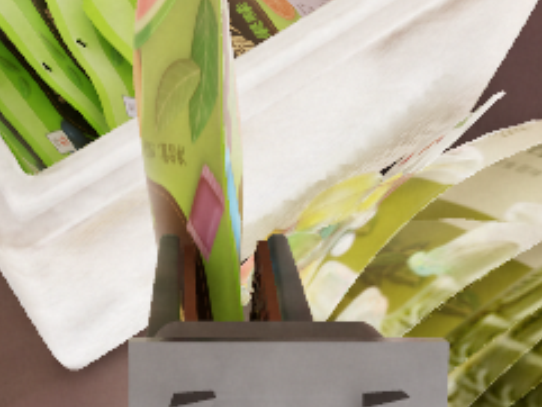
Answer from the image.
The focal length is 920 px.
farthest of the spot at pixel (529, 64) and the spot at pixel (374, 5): the spot at pixel (529, 64)
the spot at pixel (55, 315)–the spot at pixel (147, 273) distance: 1.8 inches
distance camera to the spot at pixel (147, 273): 15.6 inches
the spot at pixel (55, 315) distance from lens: 14.6 inches
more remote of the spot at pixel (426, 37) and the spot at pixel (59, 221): the spot at pixel (426, 37)
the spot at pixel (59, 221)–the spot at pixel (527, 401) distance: 8.5 inches
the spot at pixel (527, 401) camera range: 15.7 inches
